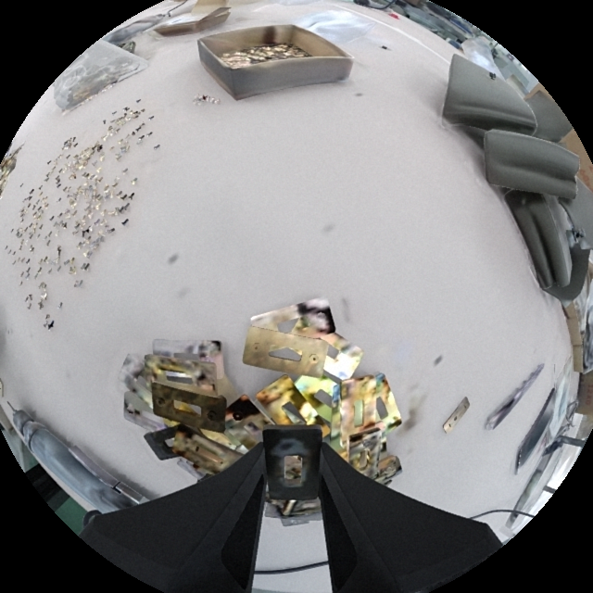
(1) Distance, the metal clasp plate @ (361, 442) to the grey green slab @ (465, 109)?
Solution: 36.7 centimeters
(2) what is distance between the point at (297, 465) and the point at (173, 359)
Solution: 9.5 centimeters
(3) How far does the camera sit from the grey green slab @ (465, 109)?
Solution: 14.9 centimeters
(4) How far away does the metal clasp plate @ (361, 442) sit from the point where this was shot?
Solution: 11.3 centimeters
